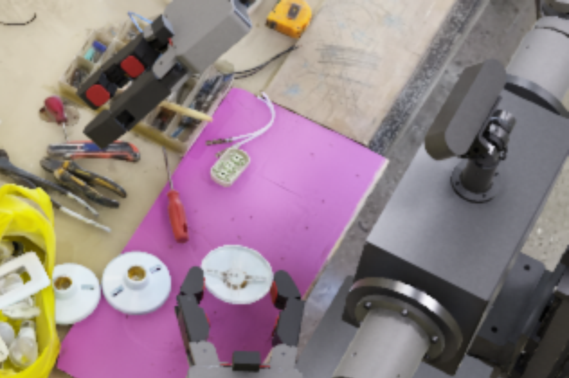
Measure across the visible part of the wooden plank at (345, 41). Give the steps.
Physical size ≈ 20.4 cm
Edge pixels: (311, 20), (408, 79)
Size in pixels = √((408 − 311)² + (79 − 20)²) = 114 px
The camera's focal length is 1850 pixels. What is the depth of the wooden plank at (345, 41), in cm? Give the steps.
Depth = focal length × physical size / size in pixels = 1850 × 20.4 / 114 = 331.1 cm
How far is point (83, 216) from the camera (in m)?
3.12
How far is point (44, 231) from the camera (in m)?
2.97
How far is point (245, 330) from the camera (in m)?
3.00
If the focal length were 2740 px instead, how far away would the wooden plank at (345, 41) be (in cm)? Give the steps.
Depth = focal length × physical size / size in pixels = 2740 × 20.4 / 114 = 490.3 cm
